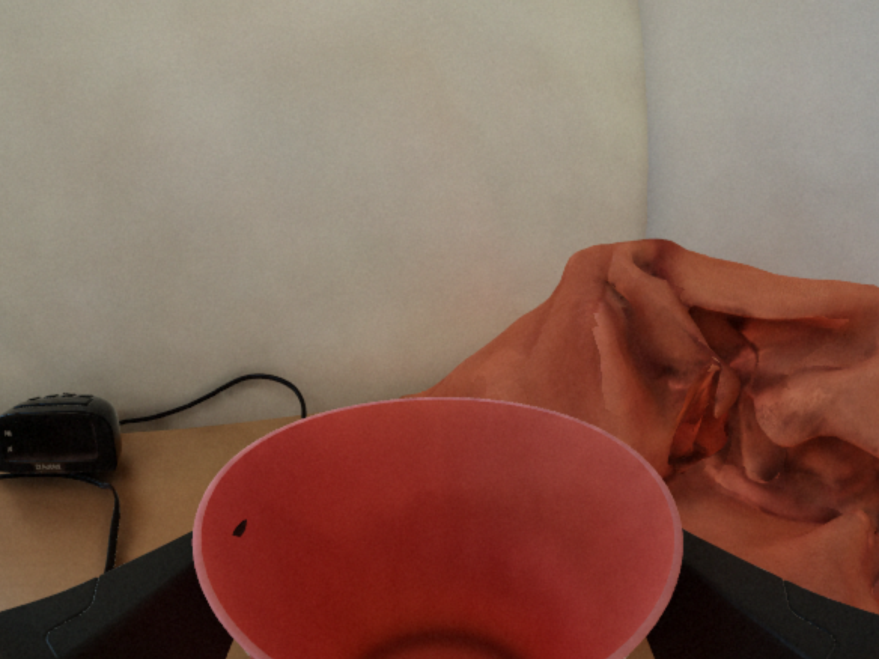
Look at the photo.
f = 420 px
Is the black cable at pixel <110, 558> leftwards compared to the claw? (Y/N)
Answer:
Y
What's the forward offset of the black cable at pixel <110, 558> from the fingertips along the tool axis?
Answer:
Approx. 4.1 cm
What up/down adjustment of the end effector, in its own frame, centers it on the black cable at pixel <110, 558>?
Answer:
7.7 cm down
